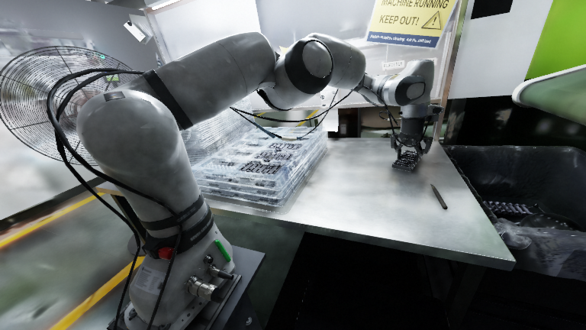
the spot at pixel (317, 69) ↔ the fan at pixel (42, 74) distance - 1.56 m
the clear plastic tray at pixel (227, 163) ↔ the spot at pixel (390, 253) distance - 1.17 m
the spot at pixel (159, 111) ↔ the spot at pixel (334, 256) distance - 1.33 m
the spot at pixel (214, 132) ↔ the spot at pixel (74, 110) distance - 0.93 m
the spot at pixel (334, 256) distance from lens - 1.31 m
